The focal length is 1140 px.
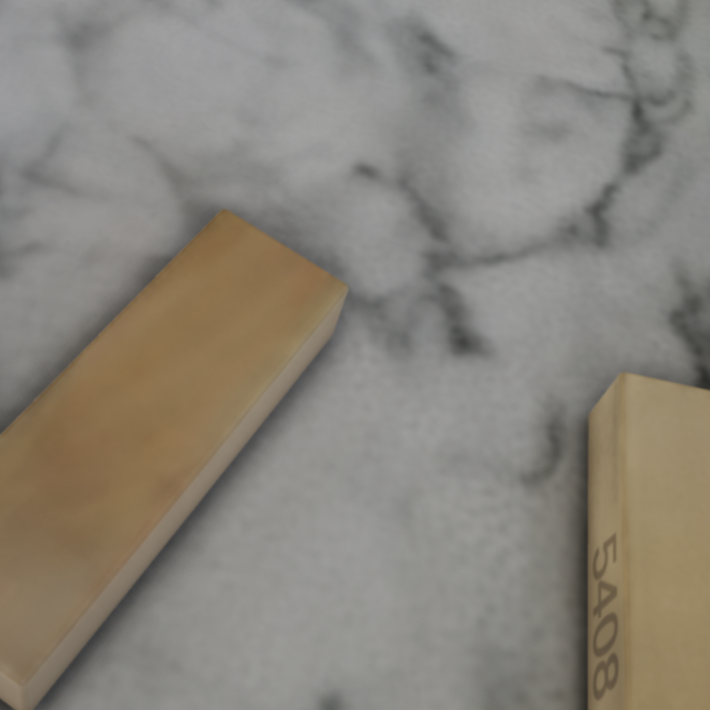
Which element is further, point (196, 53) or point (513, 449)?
point (196, 53)

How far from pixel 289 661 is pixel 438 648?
0.85 inches

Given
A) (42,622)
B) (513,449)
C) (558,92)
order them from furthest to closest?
1. (558,92)
2. (513,449)
3. (42,622)

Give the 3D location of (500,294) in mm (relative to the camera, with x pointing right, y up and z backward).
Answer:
(26, 11, -203)

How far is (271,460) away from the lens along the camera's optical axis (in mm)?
177

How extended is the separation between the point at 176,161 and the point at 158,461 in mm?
69

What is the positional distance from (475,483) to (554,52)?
4.19 inches

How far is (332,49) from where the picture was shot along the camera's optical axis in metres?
0.228

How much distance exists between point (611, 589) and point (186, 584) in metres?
0.061

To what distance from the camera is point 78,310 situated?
18.4 cm

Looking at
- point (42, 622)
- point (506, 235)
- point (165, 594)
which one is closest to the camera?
point (42, 622)

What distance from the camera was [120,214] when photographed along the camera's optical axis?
19.5 cm

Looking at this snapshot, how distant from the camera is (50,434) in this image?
0.155 meters

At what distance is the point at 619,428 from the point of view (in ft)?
0.578

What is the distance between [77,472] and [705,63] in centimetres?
17.0

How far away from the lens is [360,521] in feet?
0.573

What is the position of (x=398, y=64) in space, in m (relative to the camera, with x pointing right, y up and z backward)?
(0.009, 0.060, -0.229)

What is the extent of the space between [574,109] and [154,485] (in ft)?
0.416

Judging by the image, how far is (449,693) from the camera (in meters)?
0.164

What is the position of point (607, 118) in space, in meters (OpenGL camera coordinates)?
(0.053, 0.049, -0.233)

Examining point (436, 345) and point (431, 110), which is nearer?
point (436, 345)

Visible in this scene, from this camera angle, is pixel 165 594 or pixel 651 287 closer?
pixel 165 594

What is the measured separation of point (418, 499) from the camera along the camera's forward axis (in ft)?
0.586
